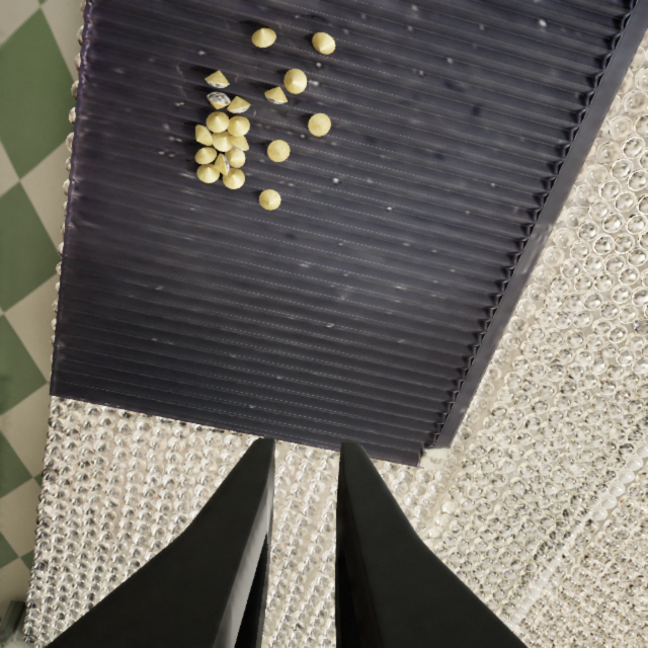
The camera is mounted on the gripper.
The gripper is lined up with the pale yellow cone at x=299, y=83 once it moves 0.2 inches to the left and 1.5 inches up.
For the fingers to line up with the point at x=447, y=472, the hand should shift 1.9 inches to the right.
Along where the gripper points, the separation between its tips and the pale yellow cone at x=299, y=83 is 4.1 inches.
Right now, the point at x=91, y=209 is 5.0 inches from the gripper tips.
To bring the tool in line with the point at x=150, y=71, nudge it left.
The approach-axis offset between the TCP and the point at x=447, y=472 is 4.6 inches.
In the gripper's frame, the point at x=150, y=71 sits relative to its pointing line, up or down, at 1.6 inches up.
